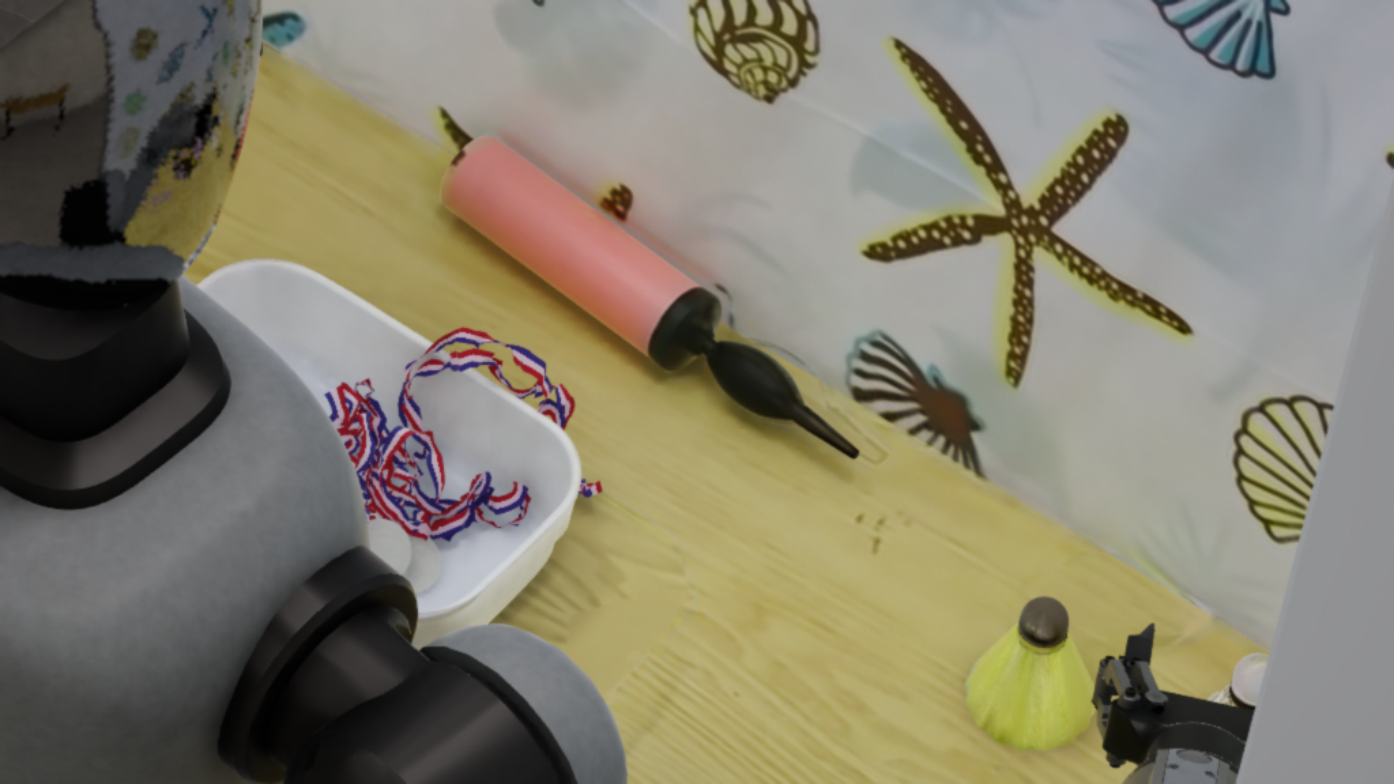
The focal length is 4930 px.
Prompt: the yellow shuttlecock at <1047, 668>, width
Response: 0.2 feet

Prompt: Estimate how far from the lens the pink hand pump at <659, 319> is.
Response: 9.0 feet

